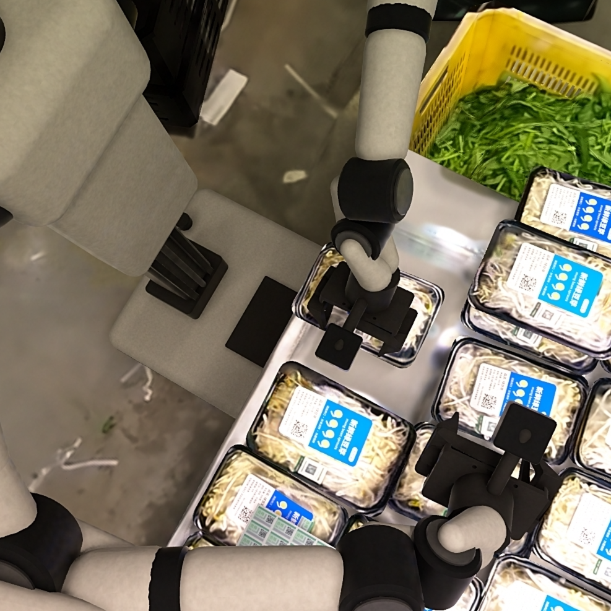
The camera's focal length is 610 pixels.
> distance from camera to the sprout pack @ (356,473)? [centimetres] No need to be exact.
72cm
> Quick one: depth of the yellow plastic basket @ (480,51)? [centimetres] No need to be exact.
131cm
> Point (345,151) or point (333,469), farther from camera?
point (345,151)
> What distance is there between the yellow plastic basket @ (480,51) and point (333,469)? [centimetres] No need to be exact.
100cm
> Please identify which of point (468,106) and point (230,551) is nearest the camera.
point (230,551)
